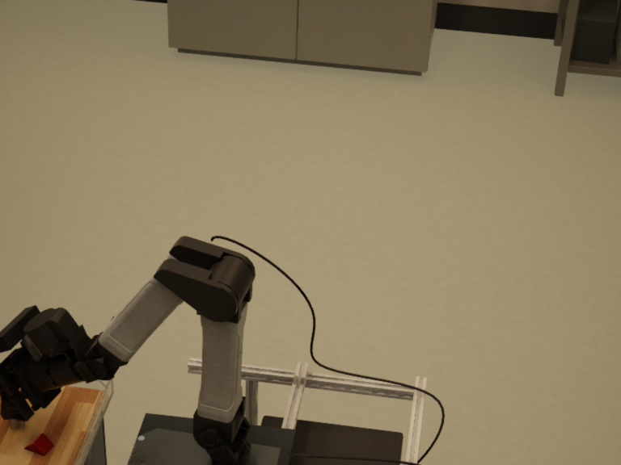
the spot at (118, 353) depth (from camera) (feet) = 6.4
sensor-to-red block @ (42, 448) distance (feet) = 6.9
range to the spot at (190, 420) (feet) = 7.1
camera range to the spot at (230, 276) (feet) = 6.0
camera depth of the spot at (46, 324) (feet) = 6.5
